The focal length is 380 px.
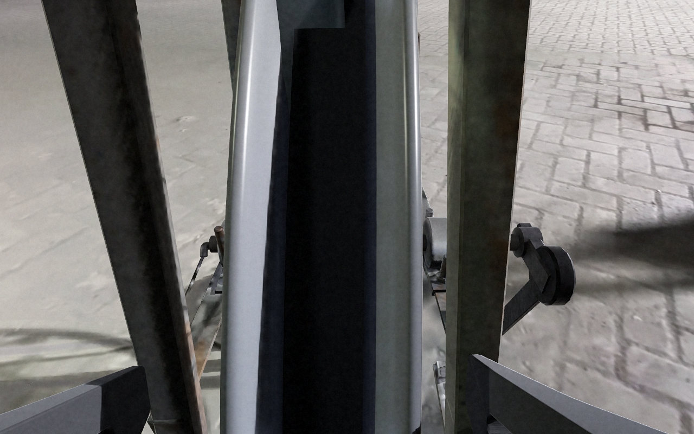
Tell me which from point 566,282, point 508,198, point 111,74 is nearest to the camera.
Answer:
point 111,74

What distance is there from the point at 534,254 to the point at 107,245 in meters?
0.338

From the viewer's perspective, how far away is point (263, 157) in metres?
0.084

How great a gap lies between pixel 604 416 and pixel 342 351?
47mm

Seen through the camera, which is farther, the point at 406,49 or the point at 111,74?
the point at 111,74

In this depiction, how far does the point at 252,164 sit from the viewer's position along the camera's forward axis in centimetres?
8.1

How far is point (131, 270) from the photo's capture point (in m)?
0.205

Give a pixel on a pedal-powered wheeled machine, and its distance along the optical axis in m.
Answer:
(329,153), 0.087 m

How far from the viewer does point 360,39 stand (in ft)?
0.304

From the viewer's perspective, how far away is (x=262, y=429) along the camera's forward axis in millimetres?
82

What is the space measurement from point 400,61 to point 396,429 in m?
0.077

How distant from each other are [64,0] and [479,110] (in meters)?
0.173

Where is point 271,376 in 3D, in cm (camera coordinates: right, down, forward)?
(-1.7, 3.6, 8.4)

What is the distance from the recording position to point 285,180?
89 millimetres

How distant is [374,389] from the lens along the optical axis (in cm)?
8.5

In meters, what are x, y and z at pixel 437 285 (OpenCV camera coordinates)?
(0.085, 0.064, 0.357)

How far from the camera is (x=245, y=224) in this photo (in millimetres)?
77

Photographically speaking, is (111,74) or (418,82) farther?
(111,74)
